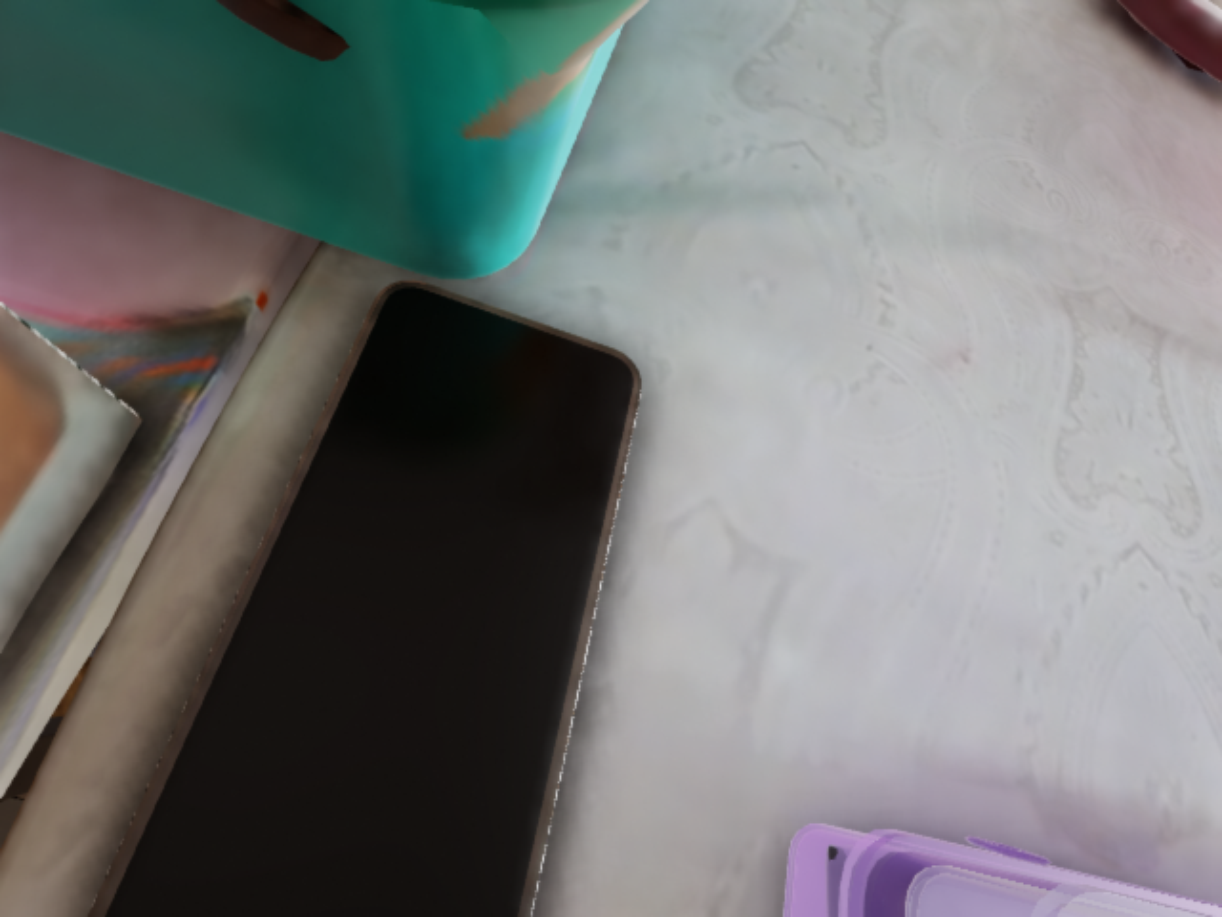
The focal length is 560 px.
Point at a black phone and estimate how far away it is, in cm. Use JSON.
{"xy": [424, 713], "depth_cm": 10.8}
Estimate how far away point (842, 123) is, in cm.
23.2
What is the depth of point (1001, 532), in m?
0.18
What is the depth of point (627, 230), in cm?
17.7
